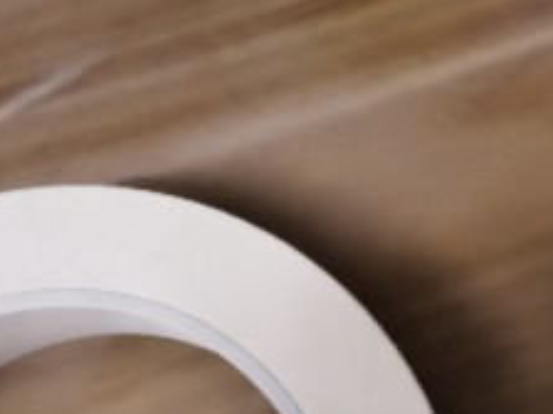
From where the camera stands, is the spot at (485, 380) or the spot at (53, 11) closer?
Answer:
the spot at (485, 380)
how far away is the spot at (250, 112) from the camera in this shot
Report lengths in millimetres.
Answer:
170 millimetres
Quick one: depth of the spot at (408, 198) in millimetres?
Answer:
160 millimetres
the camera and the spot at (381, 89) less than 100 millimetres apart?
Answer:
no
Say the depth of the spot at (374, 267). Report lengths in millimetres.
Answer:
158 millimetres
